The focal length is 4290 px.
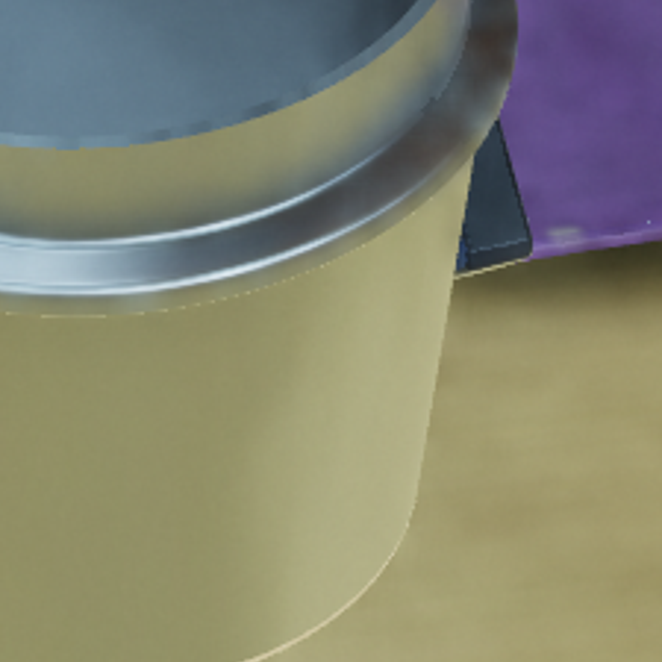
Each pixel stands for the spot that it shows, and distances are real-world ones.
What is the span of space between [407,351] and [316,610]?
31 millimetres

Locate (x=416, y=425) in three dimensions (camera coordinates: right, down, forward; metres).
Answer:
(0.008, 0.009, 0.415)

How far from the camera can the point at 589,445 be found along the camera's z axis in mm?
522

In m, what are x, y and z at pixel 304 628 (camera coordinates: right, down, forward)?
(-0.003, 0.029, 0.418)

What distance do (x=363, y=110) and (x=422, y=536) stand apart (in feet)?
0.467

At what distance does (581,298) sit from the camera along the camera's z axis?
1.799 ft

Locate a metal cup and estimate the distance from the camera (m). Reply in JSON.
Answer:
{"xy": [66, 210], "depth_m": 0.369}

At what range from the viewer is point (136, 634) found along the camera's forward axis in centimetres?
40.8

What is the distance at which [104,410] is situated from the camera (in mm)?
383

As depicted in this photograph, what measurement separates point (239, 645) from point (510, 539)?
99 mm

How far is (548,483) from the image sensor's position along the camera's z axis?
516 mm

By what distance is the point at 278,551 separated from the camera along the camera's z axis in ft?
1.331

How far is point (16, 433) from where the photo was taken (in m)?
0.387

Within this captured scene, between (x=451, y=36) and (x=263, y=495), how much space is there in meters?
0.047

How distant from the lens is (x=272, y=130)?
36.8 centimetres
